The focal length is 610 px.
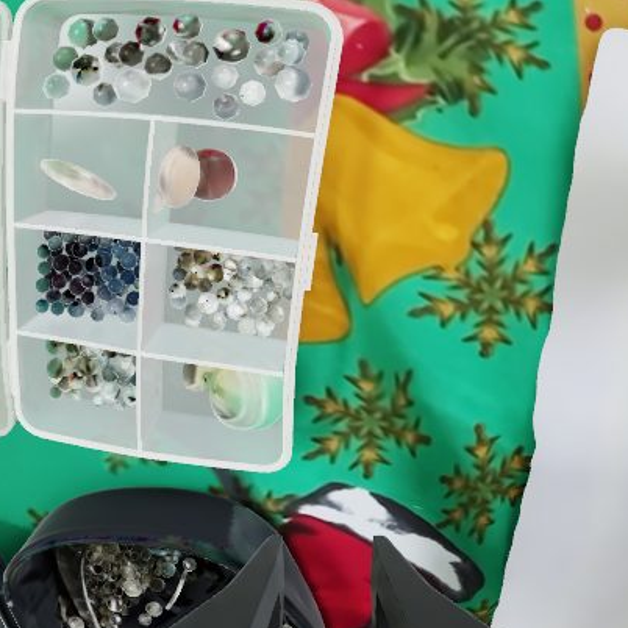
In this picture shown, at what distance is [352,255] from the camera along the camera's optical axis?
0.620 ft

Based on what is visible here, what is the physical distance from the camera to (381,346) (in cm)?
19.7

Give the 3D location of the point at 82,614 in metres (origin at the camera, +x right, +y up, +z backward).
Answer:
(-0.107, -0.132, -0.235)

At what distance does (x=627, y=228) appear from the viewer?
0.18 metres

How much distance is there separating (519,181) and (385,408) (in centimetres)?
8.7

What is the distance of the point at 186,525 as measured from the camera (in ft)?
0.62

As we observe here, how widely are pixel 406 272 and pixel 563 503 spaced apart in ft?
0.36

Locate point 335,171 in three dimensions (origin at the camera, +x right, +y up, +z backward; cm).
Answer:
(0.6, 4.4, -18.2)

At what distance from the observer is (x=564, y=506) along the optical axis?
0.21 m

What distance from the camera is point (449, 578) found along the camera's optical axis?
0.742 feet

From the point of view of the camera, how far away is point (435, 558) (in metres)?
0.22

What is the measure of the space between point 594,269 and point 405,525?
0.386ft

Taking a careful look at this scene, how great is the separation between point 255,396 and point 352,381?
35 mm

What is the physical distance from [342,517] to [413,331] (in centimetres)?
7.7

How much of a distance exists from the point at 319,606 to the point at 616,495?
0.13 metres

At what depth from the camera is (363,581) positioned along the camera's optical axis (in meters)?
0.23

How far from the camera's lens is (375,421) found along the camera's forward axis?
20.5cm

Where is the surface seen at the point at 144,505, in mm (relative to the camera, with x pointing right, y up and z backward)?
(-60, -66, -200)
